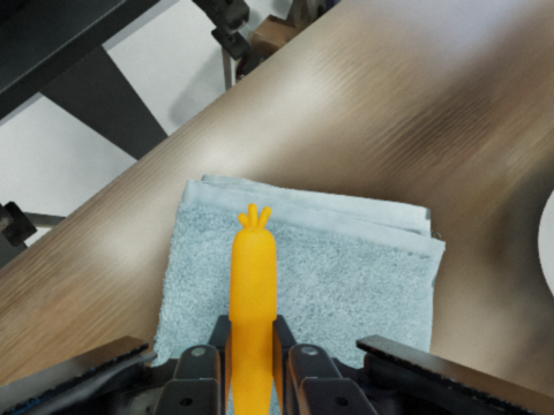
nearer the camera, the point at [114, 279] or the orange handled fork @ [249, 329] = the orange handled fork @ [249, 329]
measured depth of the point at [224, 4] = 19.6cm
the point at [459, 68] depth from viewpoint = 22.0cm
